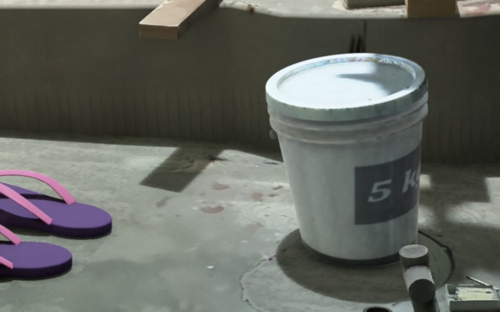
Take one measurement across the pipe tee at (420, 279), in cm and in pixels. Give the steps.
True size: about 2.7 cm
Edges: (405, 282), (432, 277)
Size in the image = sqrt((432 - 405)^2 + (282 - 277)^2) = 27 px
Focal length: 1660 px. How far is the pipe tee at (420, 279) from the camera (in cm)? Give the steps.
Distance = focal length * true size / size in the image = 1660 * 2.7 / 27 = 166.0 cm
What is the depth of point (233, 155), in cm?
207.2
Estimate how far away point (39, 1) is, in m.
2.063
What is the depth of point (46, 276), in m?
1.764
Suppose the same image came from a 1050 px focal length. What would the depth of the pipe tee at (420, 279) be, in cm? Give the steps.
Distance = focal length * true size / size in the image = 1050 * 2.7 / 27 = 105.0 cm
